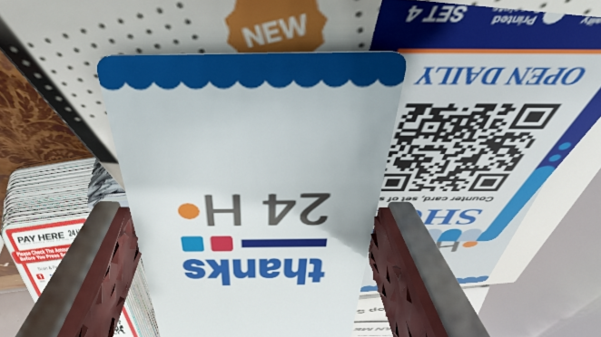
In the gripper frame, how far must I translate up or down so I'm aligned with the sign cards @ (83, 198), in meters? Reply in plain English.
In the tool frame, the vertical correction needed to align with the sign cards @ (83, 198) is 0.174 meters down.

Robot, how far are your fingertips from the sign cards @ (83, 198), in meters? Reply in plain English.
The separation between the fingertips and the sign cards @ (83, 198) measures 0.322 meters.

